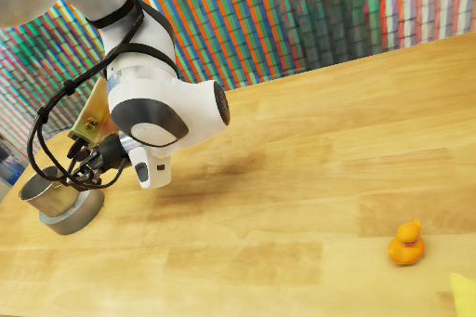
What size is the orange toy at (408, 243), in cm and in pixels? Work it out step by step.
Real size ≈ 5.6 cm
Opposite edges: (397, 262), (421, 223)
Size in the image = √((421 - 397)² + (262 - 223)²) = 46 px
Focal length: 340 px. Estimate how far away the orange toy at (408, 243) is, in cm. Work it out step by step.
Depth = focal length · real size / size in the image = 340 · 5.6 / 46 = 41.4 cm
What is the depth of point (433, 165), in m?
0.501
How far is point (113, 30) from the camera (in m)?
0.438
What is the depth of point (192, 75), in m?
1.106
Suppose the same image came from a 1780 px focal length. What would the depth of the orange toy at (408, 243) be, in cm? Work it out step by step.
Depth = focal length · real size / size in the image = 1780 · 5.6 / 46 = 216.7 cm
